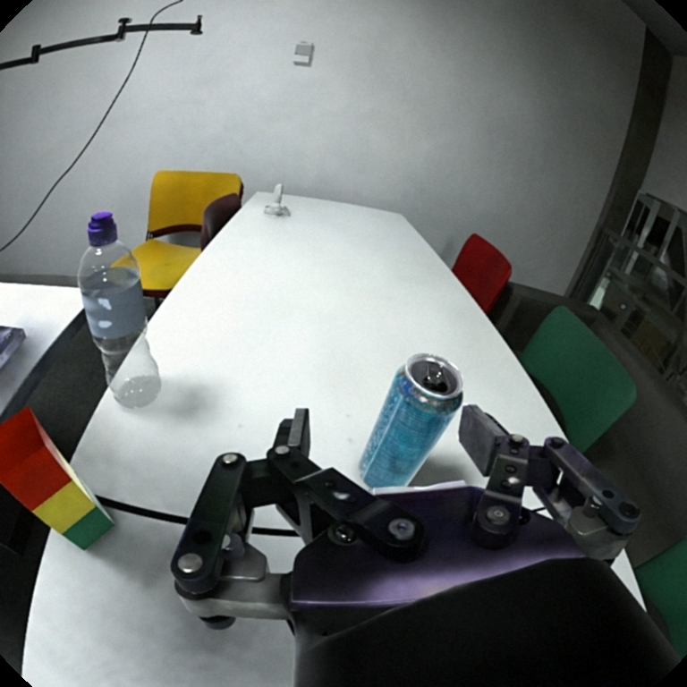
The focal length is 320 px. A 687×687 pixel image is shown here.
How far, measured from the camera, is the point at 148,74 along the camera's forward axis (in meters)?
0.998

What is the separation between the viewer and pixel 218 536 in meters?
0.067

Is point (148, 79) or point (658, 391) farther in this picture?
point (148, 79)

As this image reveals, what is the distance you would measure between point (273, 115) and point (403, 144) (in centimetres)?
67.3

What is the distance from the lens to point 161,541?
23.7 cm

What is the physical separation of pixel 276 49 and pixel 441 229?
4.361 ft

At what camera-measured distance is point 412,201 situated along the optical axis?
1595 mm

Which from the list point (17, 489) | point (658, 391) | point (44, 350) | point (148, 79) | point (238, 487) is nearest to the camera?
point (238, 487)

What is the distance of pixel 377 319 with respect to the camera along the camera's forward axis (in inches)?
25.30

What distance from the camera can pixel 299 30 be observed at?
0.988 meters

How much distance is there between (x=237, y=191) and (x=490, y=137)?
53.35 inches

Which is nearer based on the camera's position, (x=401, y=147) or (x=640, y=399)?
(x=640, y=399)

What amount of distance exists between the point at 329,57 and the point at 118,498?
175.6 centimetres

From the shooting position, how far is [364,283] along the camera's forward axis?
770 mm

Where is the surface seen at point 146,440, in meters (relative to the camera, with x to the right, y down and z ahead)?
(-0.239, 0.117, 0.323)

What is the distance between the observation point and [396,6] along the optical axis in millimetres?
914

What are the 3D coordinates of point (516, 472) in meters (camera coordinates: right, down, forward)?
(0.055, 0.041, 0.085)
